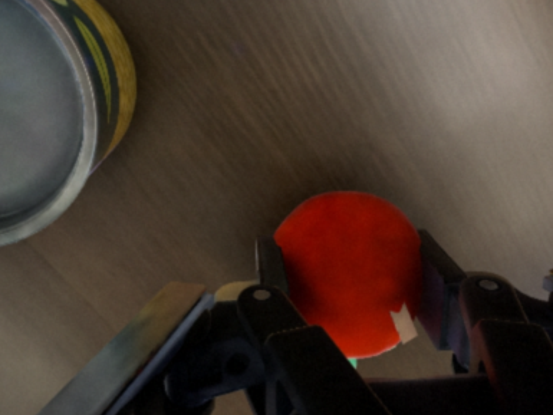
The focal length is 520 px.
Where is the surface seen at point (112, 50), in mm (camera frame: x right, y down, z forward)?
(-44, -42, 138)

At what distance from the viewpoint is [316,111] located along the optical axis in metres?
0.172

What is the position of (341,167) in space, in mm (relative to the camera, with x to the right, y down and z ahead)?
(22, -14, 179)

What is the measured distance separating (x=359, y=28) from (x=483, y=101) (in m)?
0.049

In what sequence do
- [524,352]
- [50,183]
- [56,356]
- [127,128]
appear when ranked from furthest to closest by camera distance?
[56,356], [127,128], [50,183], [524,352]

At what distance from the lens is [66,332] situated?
0.193 metres

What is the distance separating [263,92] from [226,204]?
40 millimetres

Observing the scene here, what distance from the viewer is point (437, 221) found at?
0.189m

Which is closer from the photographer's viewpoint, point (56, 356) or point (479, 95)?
point (479, 95)

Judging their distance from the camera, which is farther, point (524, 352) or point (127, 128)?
point (127, 128)

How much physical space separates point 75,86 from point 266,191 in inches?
3.12

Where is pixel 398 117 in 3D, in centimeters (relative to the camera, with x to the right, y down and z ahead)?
(4.0, -3.0, 17.5)

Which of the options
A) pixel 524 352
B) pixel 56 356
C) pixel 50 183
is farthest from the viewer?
pixel 56 356

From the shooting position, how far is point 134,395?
0.300 feet

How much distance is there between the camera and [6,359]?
0.195 m

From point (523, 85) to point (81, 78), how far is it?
140 mm

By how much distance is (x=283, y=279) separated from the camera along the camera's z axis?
13.7 centimetres

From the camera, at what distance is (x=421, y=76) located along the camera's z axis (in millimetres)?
171

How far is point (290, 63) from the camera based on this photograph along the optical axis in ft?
0.544

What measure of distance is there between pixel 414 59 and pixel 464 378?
0.106 m

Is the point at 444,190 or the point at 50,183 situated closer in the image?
the point at 50,183

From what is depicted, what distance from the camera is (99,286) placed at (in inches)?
7.37

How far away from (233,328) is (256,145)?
0.236 ft
